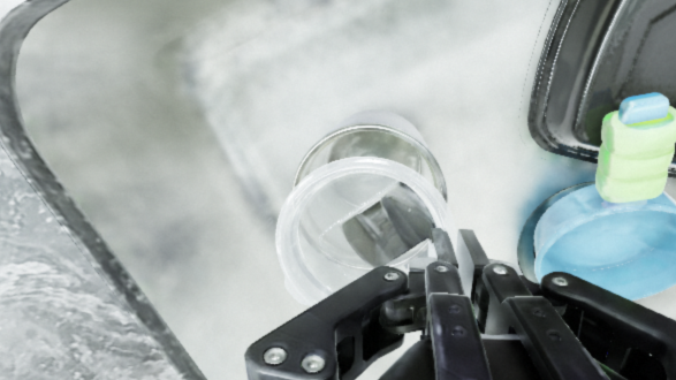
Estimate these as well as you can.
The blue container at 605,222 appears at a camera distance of 29 centimetres.
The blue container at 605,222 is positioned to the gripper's right.
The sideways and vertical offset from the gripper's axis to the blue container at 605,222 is 15 centimetres right and 3 centimetres down.
